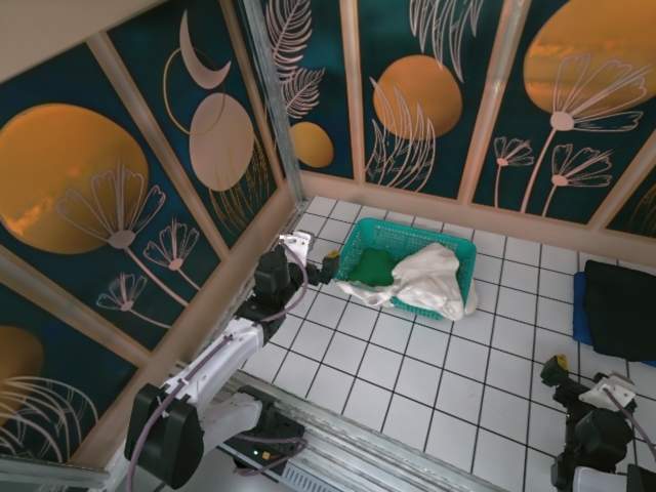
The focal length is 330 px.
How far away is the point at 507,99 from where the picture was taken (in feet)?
2.532

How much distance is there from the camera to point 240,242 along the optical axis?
108.1cm

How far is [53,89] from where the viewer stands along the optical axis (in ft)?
1.715

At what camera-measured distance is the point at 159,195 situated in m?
0.751

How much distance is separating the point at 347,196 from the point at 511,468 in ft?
3.003

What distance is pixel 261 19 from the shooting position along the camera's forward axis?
0.857 meters

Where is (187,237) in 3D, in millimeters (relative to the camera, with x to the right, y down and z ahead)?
(-368, -23, 861)

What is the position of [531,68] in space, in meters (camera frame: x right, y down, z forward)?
(0.436, -0.381, 0.706)

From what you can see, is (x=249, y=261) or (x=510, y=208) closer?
(x=510, y=208)

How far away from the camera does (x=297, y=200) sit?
4.390 ft

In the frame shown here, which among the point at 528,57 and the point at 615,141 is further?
the point at 615,141

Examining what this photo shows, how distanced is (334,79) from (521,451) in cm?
101.1

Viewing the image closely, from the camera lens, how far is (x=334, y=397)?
0.832 m

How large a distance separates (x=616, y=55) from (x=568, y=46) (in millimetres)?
86

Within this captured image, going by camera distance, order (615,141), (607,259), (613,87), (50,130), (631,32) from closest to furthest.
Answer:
(50,130) < (631,32) < (613,87) < (615,141) < (607,259)

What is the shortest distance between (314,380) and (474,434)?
1.285 ft

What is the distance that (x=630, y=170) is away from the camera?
777mm
